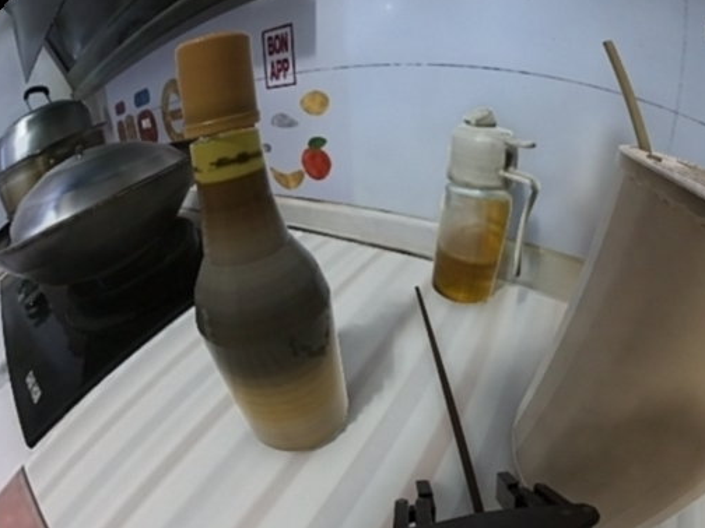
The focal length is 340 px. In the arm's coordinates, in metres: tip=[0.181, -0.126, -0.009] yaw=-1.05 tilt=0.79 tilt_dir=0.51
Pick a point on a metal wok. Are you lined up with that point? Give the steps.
Metal wok: at (81, 247)
Spot straight below the gripper: (457, 503)
Error right in the image ≈ -0.335 m
Error up in the image ≈ 0.162 m
Image right, in the arm's axes = (cos(yaw), sin(yaw)) = (cos(-1.05), sin(-1.05)) = (0.498, -0.867)
Image up, in the arm's axes = (-sin(yaw), cos(yaw)) = (0.867, 0.498)
Move = error right * image right + error up * image up = -0.335 * (0.498, -0.867) + 0.162 * (0.867, 0.498) = (-0.026, 0.371) m
Goal = tip + move = (0.181, -0.126) + (-0.026, 0.371) = (0.155, 0.245) m
Distance to move = sqrt((-0.026)^2 + 0.371^2) = 0.372 m
Lined up (within 0.02 m)? 0.372 >= 0.02, so no
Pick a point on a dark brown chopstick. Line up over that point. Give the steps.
Dark brown chopstick: at (460, 439)
Spot straight below the gripper: (457, 503)
Error right in the image ≈ 0.009 m
Error up in the image ≈ 0.046 m
Image right, in the arm's axes = (cos(yaw), sin(yaw)) = (cos(-1.05), sin(-1.05)) = (0.498, -0.867)
Image up, in the arm's axes = (-sin(yaw), cos(yaw)) = (0.867, 0.498)
Move = error right * image right + error up * image up = 0.009 * (0.498, -0.867) + 0.046 * (0.867, 0.498) = (0.044, 0.015) m
Goal = tip + move = (0.181, -0.126) + (0.044, 0.015) = (0.225, -0.111) m
Distance to move = sqrt(0.044^2 + 0.015^2) = 0.046 m
Lined up before the move (within 0.02 m)? 0.046 >= 0.02, so no
